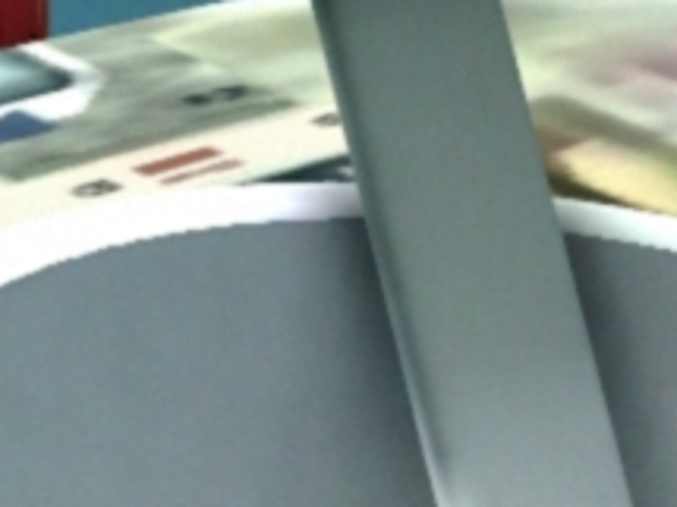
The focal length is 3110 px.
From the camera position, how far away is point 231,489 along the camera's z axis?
0.499 meters

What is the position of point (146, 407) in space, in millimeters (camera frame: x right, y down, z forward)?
(-30, 24, 482)

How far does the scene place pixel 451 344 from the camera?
475mm

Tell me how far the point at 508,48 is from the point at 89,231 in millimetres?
75

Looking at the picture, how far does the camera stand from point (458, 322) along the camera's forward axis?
1.563ft

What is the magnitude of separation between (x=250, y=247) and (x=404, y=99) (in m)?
0.033

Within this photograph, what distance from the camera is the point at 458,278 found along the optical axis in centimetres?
47.8

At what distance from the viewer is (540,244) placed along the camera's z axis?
1.590ft

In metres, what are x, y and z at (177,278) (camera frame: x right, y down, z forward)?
(-0.025, 0.004, 0.477)

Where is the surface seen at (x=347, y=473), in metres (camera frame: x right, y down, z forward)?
(0.002, 0.036, 0.507)

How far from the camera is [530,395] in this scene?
0.478m

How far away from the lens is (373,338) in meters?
0.499

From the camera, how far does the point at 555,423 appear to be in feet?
1.572

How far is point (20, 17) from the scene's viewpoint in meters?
2.009

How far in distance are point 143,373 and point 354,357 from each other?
1.51 inches
